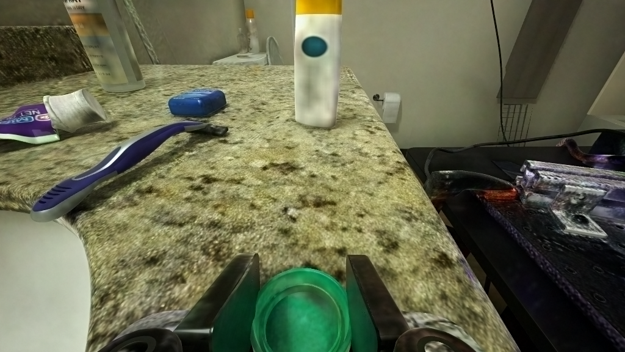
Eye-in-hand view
Operator: What depth does the camera see the blue dental floss box near column 199, row 102 at?
[A] 3 cm
[B] 24 cm
[C] 12 cm
[D] 6 cm
Robot: B
Operator: Tell me if the spray bottle near column 107, row 22 is beyond 20 cm from the camera.
[A] No
[B] Yes
Robot: B
Operator: Calculate the distance from the blue dental floss box near column 199, row 102 to the spot at pixel column 207, row 49.
[A] 49 cm
[B] 97 cm
Robot: B
Operator: So how far away from us is the purple razor near column 74, row 195 in this picture?
[A] 21 cm
[B] 7 cm
[C] 12 cm
Robot: C
Operator: What's the 3D distance the small bottle near column 310, row 110 to the spray bottle near column 107, row 22?
[A] 59 cm
[B] 30 cm
[C] 114 cm
[D] 16 cm
Robot: B
Operator: Which is closer to the camera if you compare the spot at pixel column 73, row 167 and the spot at pixel column 237, row 6?
[A] the spot at pixel column 237, row 6
[B] the spot at pixel column 73, row 167
Robot: B
